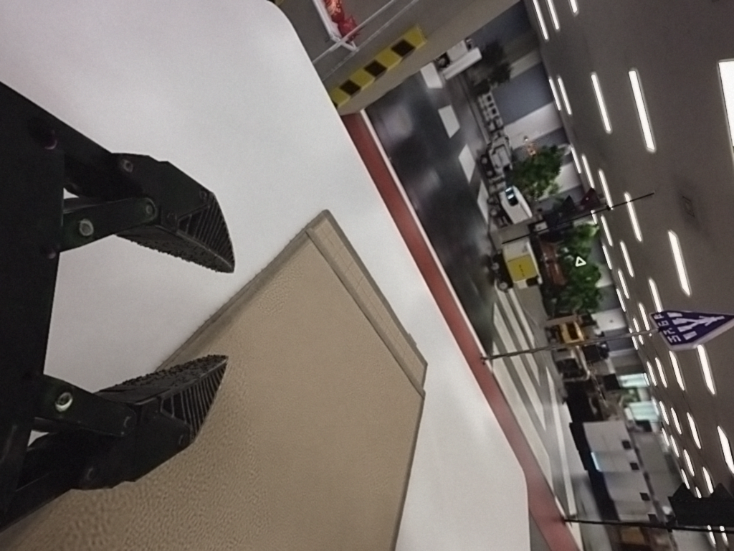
Of the pair the point at 41,348 and the rack seen at 330,25, the one farther out is the rack seen at 330,25.
The camera is separated from the point at 212,516 by 23.3 centimetres.
The camera depth at the point at 212,213 is 15.4 centimetres.
